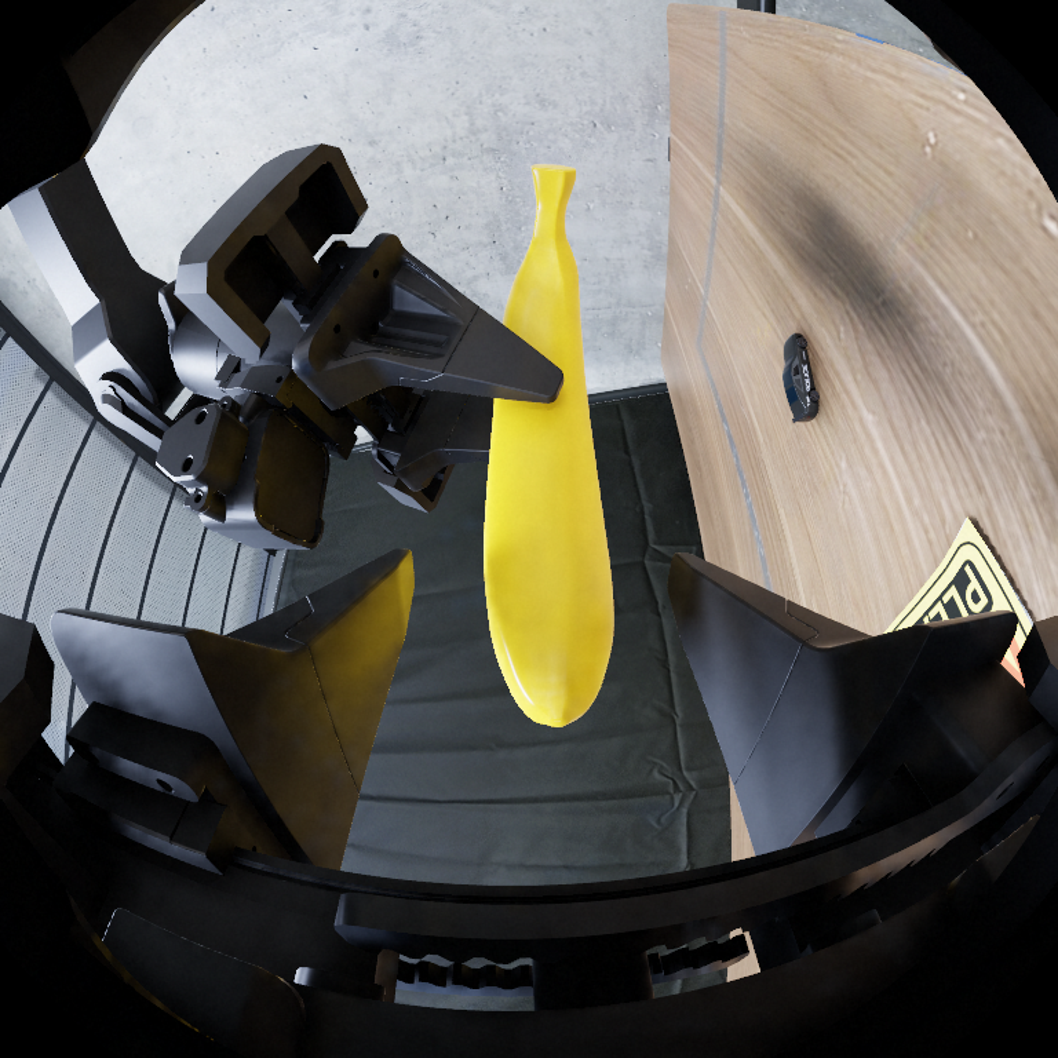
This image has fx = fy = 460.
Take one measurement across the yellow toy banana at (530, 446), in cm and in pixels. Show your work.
Real span ≈ 3.3 cm
Opposite edges: (490, 450), (592, 441)
Span in the image = √((592 − 490)² + (450 − 441)²) = 102 px
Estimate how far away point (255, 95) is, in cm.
37.5
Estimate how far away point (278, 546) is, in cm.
17.1
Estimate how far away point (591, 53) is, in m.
0.385
